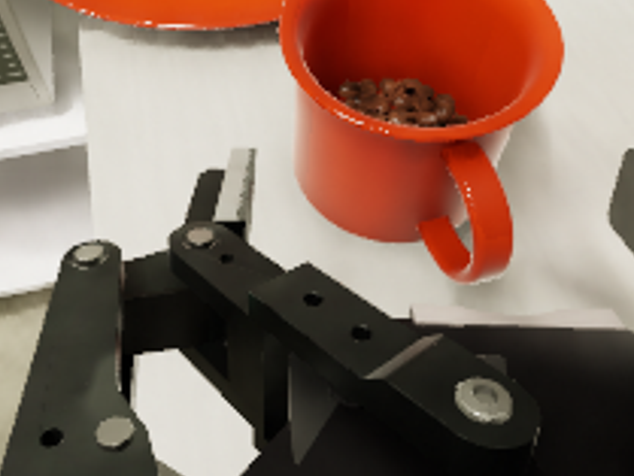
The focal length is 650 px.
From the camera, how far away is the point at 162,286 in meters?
0.113

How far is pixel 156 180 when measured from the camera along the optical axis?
267 millimetres

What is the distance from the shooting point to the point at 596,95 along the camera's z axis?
301 mm

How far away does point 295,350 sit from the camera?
0.092m

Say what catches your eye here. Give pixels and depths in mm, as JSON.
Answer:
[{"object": "red mug", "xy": [368, 150], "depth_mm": 208}]

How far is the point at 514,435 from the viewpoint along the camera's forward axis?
0.244 ft

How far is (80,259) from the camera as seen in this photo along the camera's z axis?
10.5 cm

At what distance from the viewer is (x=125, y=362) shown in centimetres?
11.5

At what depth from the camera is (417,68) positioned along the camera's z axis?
0.276 meters

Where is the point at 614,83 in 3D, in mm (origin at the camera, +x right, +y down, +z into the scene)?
(131, -73, 305)

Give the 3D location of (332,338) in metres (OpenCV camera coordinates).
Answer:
(0.001, 0.013, 0.088)
